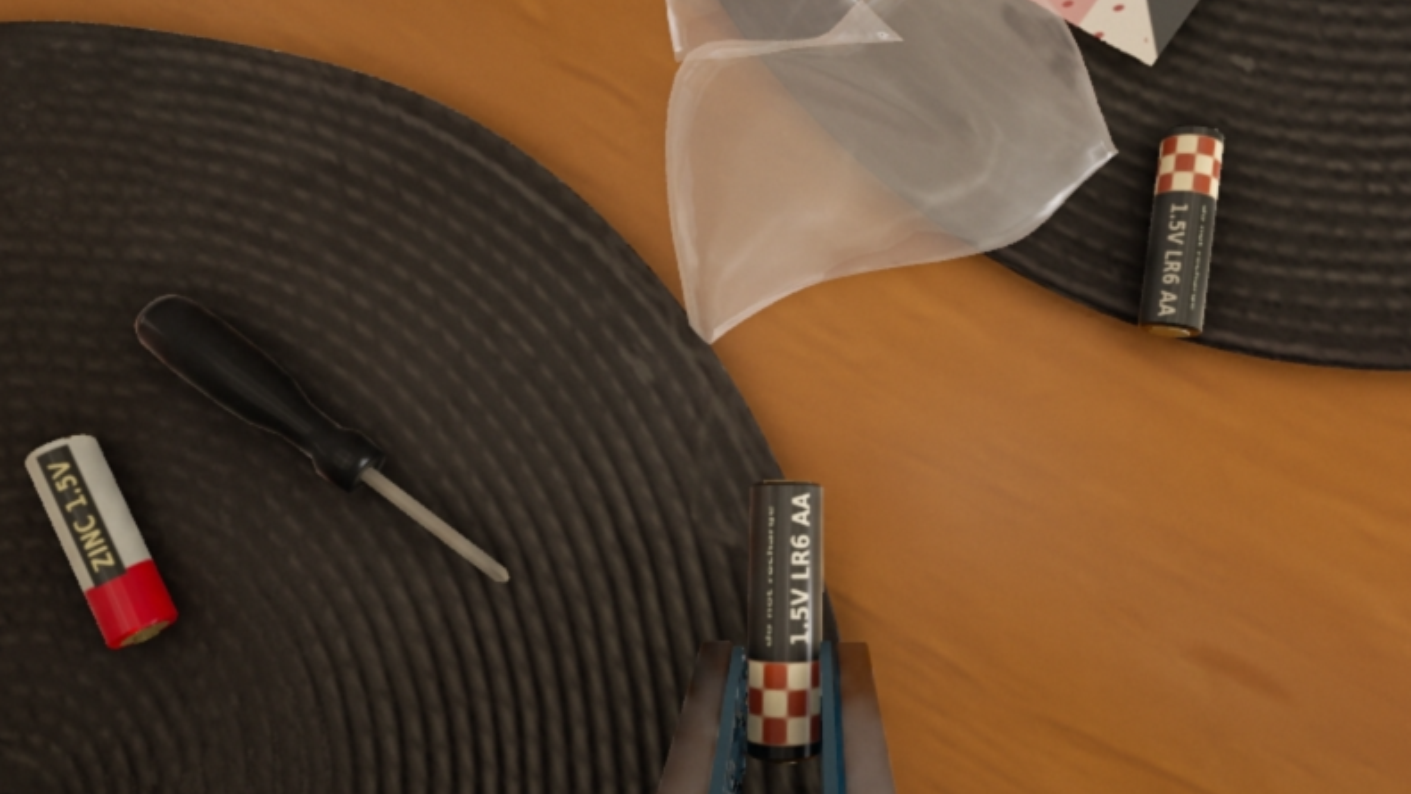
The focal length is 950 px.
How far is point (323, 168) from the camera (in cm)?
24.3
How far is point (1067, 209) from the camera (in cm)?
23.6
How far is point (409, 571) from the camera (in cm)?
22.7
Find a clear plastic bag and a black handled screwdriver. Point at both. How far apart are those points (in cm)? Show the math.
Clear plastic bag: at (926, 65), depth ~ 23.3 cm
Black handled screwdriver: at (239, 389), depth ~ 22.0 cm
Gap in the image plane ~ 17.9 cm
Depth gap = 23.3 - 22.0 = 1.3 cm
Straight-line distance = sqrt(gap in the image plane**2 + depth gap**2) = sqrt(17.9**2 + 1.3**2) = 17.9 cm
